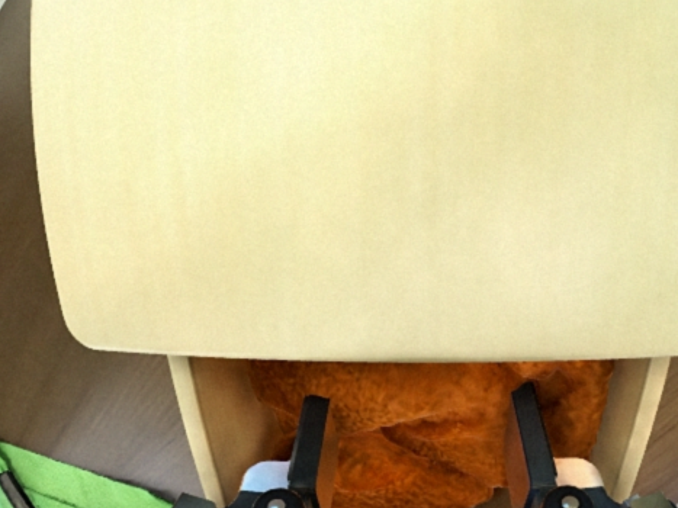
Prompt: Figure out the depth difference between pixel x=55, y=331 and the closer pixel x=193, y=183
A: 29.7 cm B: 59.8 cm C: 14.7 cm
Response: C

Prompt: Estimate the distance that separates pixel x=340, y=211 and pixel x=646, y=167.
A: 17.3 cm B: 5.1 cm C: 9.4 cm
Response: B

Prompt: How far is pixel x=485, y=346 away from pixel x=449, y=160?
A: 3.2 cm B: 6.0 cm
Response: A

Prompt: Tell me how far into the scene pixel x=475, y=288 sits, measured from the camera.
A: 14.3 cm B: 7.8 cm
Response: B

Prompt: camera to pixel x=646, y=167 distance pls
A: 2.1 cm B: 6.8 cm C: 3.8 cm D: 1.2 cm
Response: B

Prompt: Guess how far pixel x=340, y=211 is from the lens.
A: 7.7 cm B: 3.5 cm
Response: A

